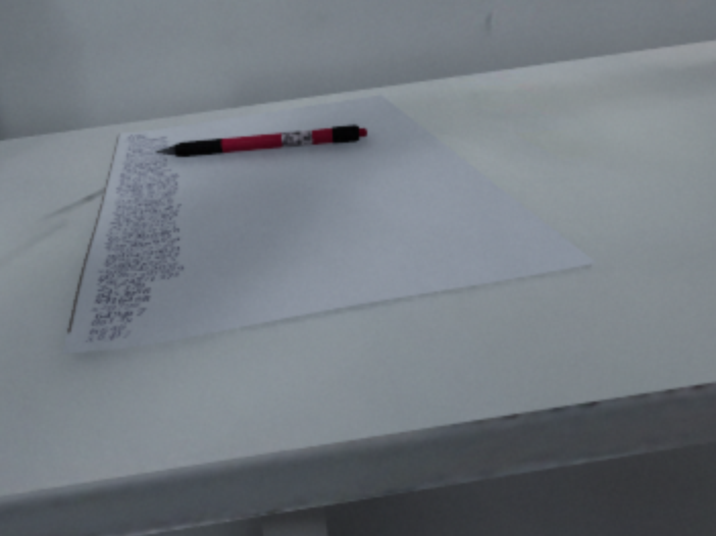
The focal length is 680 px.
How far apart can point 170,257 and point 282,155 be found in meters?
0.140

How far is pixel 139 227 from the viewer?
345 mm

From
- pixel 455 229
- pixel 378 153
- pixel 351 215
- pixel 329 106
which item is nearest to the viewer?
pixel 455 229

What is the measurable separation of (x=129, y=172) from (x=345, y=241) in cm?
18.3

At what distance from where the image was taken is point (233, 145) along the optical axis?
1.432ft

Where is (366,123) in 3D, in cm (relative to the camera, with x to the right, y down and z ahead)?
(0.5, -10.3, 47.7)

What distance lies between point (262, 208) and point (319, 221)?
0.037m

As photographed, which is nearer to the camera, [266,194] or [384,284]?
[384,284]

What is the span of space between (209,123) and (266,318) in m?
0.293

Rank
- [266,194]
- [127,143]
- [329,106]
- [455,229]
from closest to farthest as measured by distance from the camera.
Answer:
[455,229], [266,194], [127,143], [329,106]

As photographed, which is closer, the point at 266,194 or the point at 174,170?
the point at 266,194

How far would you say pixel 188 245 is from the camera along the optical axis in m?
0.323

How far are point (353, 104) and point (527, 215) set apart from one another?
233 millimetres

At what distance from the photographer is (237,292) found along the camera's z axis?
0.923 feet

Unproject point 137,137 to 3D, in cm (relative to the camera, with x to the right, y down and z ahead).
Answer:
(-16.6, -9.8, 49.1)

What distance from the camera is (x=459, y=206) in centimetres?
34.2

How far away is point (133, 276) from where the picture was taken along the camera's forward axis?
298mm

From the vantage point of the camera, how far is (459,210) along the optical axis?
0.338 m

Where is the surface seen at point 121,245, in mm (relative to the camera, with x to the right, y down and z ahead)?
(-117, -11, 325)

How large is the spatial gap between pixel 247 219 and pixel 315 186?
0.051 m

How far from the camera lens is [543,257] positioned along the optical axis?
292 millimetres

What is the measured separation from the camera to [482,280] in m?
0.279

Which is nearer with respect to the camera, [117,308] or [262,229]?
[117,308]
